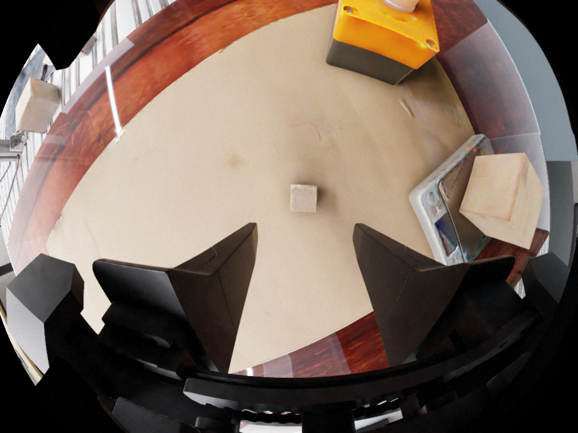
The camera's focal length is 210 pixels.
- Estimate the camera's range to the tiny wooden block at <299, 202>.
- 146 mm
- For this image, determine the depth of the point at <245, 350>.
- 189 mm
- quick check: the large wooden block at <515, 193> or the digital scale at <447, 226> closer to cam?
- The large wooden block
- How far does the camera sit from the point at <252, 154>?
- 160 mm
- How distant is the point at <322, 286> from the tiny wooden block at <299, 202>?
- 82 mm
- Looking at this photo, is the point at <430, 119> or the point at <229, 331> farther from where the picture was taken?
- The point at <430, 119>
